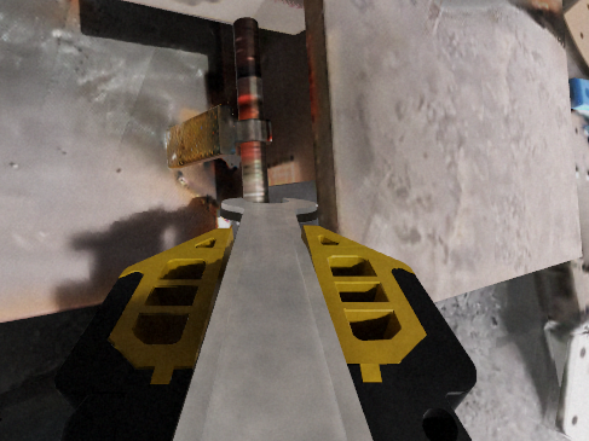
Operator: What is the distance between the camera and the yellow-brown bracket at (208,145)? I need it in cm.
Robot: 25.5 centimeters
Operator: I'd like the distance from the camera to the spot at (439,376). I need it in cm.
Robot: 8.4 centimeters
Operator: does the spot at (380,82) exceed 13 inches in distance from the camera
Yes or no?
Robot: No
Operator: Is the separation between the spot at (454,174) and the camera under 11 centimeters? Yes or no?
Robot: No
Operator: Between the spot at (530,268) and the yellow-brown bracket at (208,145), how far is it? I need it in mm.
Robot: 216 millimeters
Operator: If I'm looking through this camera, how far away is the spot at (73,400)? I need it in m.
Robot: 0.078 meters
